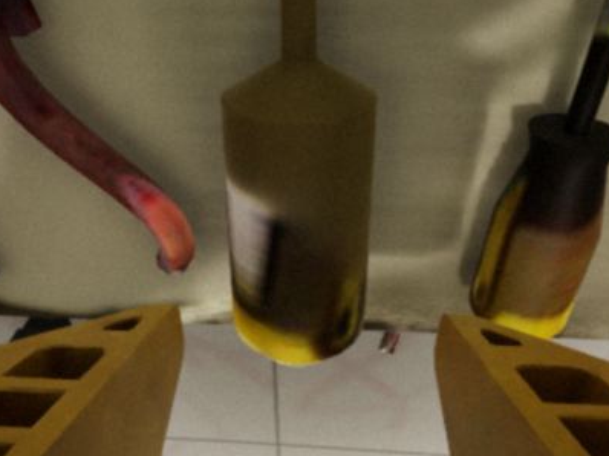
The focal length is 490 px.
Q: distance the yellow handled screwdriver at (547, 270) and pixel (352, 218)
Report lengths in metres.
A: Roughly 0.054 meters.
Q: From where this photo was taken, how far away is pixel (358, 181), in metres?
A: Roughly 0.112 meters.
Q: Guess how far pixel (352, 218) is from the lens. Report lengths in metres.
A: Roughly 0.116 meters.
Q: What's the camera depth reading for the yellow handled screwdriver at (547, 270), in metres?
A: Roughly 0.129 meters.
Q: Which is further off, pixel (465, 351) or pixel (597, 416)?
A: Pixel (465, 351).
Q: need distance pixel (465, 351) to pixel (312, 352)
Report lengths in metres.
A: Roughly 0.057 meters.
